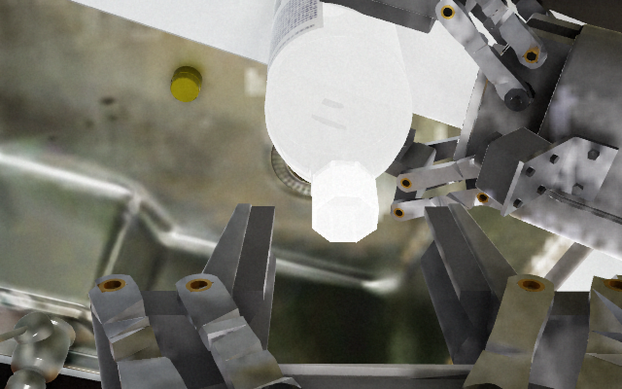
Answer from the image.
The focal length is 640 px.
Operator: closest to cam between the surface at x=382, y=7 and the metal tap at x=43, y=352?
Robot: the surface at x=382, y=7
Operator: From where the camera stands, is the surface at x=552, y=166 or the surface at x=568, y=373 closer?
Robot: the surface at x=568, y=373
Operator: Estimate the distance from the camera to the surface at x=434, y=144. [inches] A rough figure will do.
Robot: approximately 13 in
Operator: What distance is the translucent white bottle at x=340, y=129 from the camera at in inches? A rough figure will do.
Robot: approximately 10 in
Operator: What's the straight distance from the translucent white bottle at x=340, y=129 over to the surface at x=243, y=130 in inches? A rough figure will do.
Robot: approximately 18 in
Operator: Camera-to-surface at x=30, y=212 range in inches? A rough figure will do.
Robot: approximately 27 in
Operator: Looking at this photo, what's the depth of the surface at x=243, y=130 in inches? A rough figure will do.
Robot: approximately 28 in
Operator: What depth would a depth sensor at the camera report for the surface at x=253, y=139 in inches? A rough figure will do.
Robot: approximately 28 in
